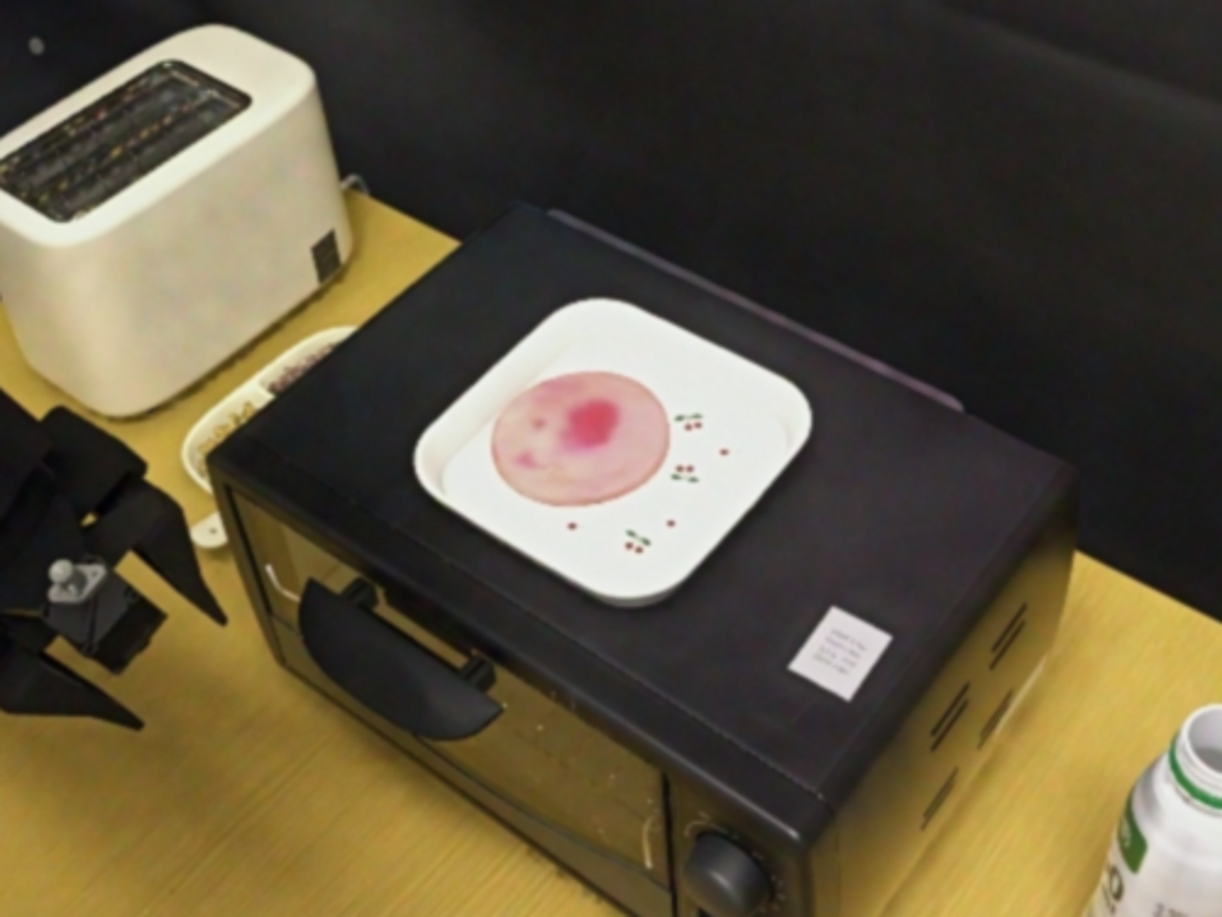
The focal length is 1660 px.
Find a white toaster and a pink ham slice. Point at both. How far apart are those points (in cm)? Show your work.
White toaster: at (167, 231), depth ~ 101.7 cm
Pink ham slice: at (573, 421), depth ~ 78.3 cm
Offset across the image ~ 27.1 cm
Depth offset = 101.7 - 78.3 = 23.4 cm
Straight-line distance = sqrt(offset across the image**2 + depth offset**2) = sqrt(27.1**2 + 23.4**2) = 35.8 cm
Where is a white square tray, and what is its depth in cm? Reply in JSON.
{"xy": [731, 458], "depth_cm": 76.4}
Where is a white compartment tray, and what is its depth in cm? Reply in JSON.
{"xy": [196, 438], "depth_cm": 105.2}
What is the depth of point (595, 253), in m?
0.876
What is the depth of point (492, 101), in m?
1.232
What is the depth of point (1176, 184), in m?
0.928
